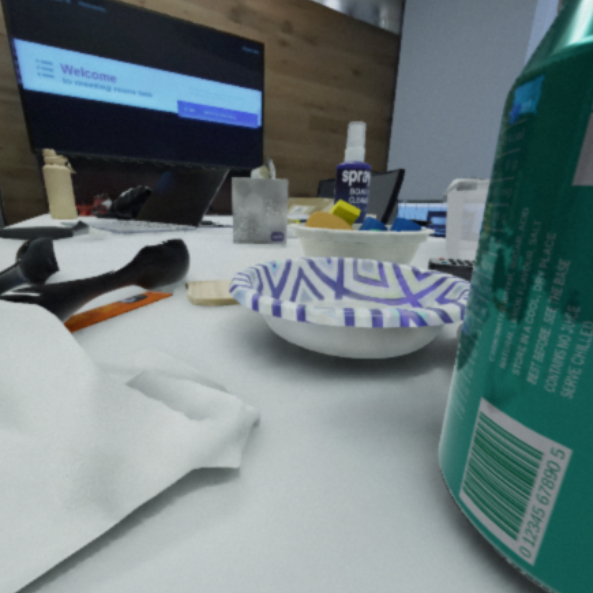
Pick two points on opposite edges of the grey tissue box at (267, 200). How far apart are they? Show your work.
Actual size ~ 11.3 cm
Edges: (232, 200), (287, 200)
Apparent size = 287 - 232 = 55 px
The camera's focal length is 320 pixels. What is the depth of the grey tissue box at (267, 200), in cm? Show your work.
Distance = focal length * actual size / apparent size = 320 * 11.3 / 55 = 65.7 cm
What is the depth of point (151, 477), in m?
0.09
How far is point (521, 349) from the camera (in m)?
0.06
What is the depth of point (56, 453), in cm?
8.9
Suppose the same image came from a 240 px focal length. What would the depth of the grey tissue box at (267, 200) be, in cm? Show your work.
Distance = focal length * actual size / apparent size = 240 * 11.3 / 55 = 49.3 cm
